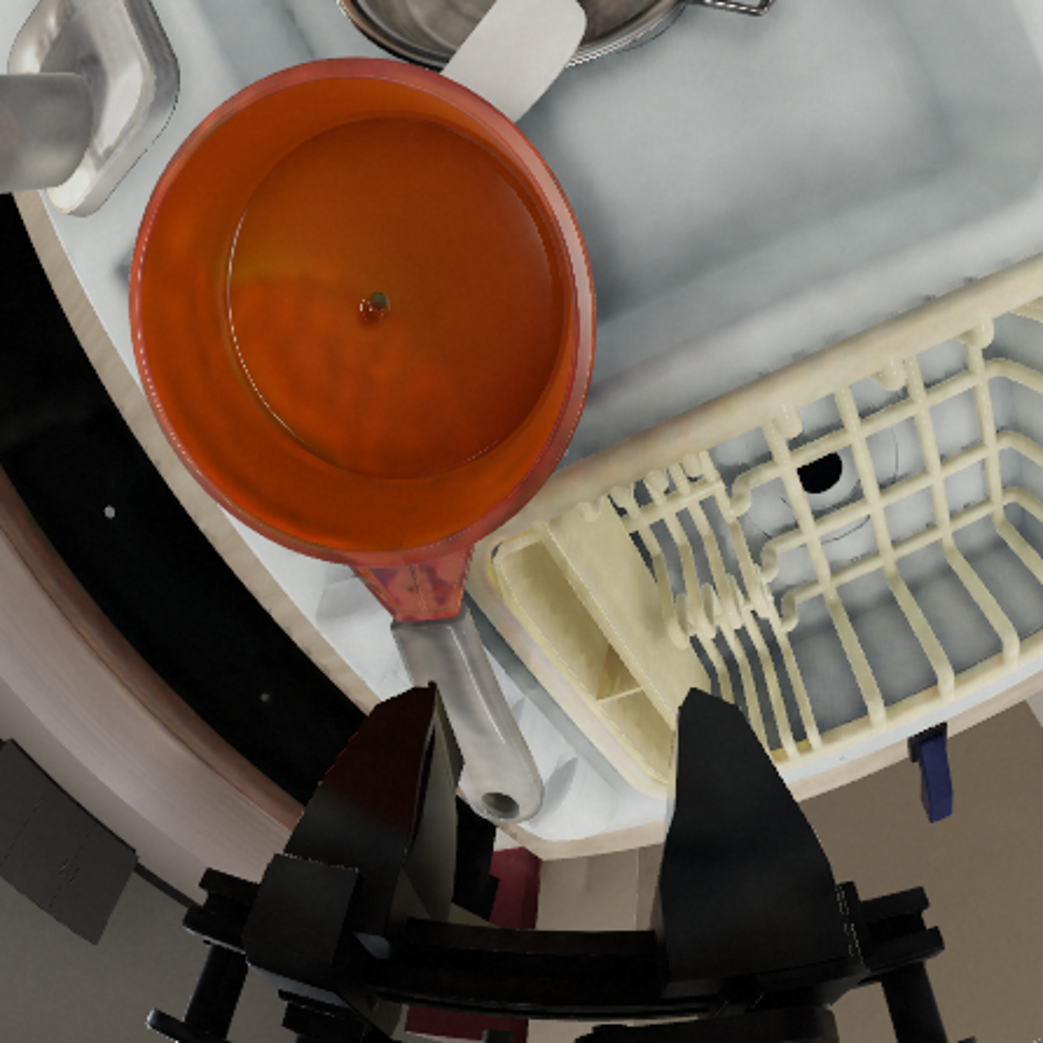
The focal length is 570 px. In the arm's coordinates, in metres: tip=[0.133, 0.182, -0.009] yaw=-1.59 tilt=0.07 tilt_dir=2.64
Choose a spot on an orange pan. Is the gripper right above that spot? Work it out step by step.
Orange pan: pixel (370, 415)
Where the gripper would land: (579, 581)
Offset right in the image ≈ -0.047 m
Offset up in the image ≈ 0.040 m
Image right, in the arm's axes = (cos(yaw), sin(yaw)) = (cos(-1.59), sin(-1.59)) = (-0.019, -1.000)
Image up, in the arm's axes = (-sin(yaw), cos(yaw)) = (1.000, -0.019)
Move = offset right × image right + offset up × image up = -0.047 × (-0.019, -1.000) + 0.040 × (1.000, -0.019) = (0.041, 0.046) m
Target = tip + move = (0.133, 0.182) + (0.041, 0.046) = (0.174, 0.228) m
Length of the move = √(0.041² + 0.046²) = 0.062 m
Lined up (within 0.02 m)? 0.062 ≥ 0.02, so no
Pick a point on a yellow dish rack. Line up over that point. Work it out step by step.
Yellow dish rack: pixel (569, 637)
Where the gripper would land: (579, 581)
Offset right in the image ≈ -0.004 m
Offset up in the image ≈ -0.026 m
Image right, in the arm's axes = (cos(yaw), sin(yaw)) = (cos(-1.59), sin(-1.59)) = (-0.019, -1.000)
Image up, in the arm's axes = (-sin(yaw), cos(yaw)) = (1.000, -0.019)
Move = offset right × image right + offset up × image up = -0.004 × (-0.019, -1.000) + (-0.026) × (1.000, -0.019) = (-0.026, 0.004) m
Target = tip + move = (0.133, 0.182) + (-0.026, 0.004) = (0.107, 0.186) m
Length of the move = √((-0.026)² + 0.004²) = 0.026 m
Lined up to begin with (within 0.02 m)? 0.026 ≥ 0.02, so no
